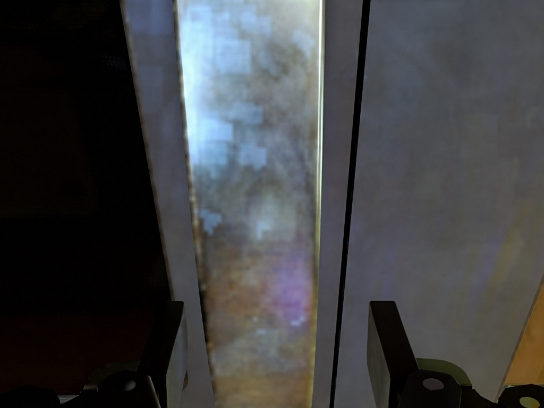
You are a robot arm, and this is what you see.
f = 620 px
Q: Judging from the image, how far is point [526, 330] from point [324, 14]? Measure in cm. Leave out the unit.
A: 29.1
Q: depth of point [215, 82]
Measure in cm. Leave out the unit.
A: 13.2
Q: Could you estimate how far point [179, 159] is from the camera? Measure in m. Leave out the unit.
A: 0.187
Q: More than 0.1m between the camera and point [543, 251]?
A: yep
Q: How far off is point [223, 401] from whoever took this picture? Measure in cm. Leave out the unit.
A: 20.5
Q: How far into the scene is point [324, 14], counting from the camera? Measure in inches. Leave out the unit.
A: 5.1
